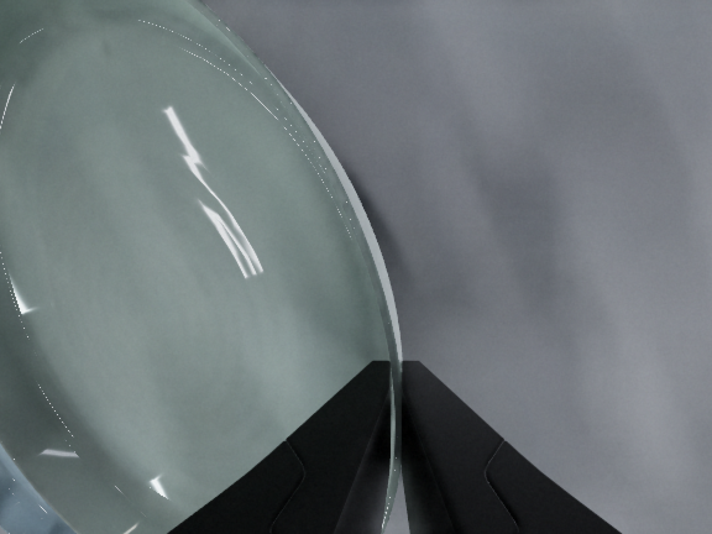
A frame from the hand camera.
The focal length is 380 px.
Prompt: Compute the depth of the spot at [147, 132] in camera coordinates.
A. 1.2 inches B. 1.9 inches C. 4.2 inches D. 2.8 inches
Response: C

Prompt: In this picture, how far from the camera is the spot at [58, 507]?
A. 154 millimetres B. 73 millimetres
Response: A

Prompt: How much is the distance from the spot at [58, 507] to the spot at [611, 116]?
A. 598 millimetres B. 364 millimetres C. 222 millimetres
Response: C

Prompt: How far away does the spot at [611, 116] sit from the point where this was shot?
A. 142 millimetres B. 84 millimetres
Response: B

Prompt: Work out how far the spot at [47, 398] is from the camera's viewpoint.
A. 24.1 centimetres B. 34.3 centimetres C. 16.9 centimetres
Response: C

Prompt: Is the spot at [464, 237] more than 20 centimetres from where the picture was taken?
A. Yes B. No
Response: B

